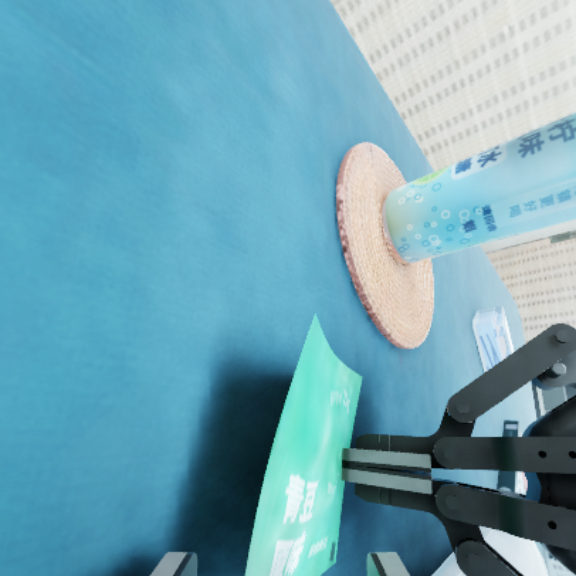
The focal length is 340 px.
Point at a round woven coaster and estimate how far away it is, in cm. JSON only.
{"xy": [389, 305], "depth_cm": 22.9}
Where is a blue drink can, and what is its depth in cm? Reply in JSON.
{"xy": [546, 175], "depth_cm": 17.9}
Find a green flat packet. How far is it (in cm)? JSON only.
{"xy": [302, 447], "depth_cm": 10.5}
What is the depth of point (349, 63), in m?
0.260
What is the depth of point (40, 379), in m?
0.082
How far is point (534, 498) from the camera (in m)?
0.128
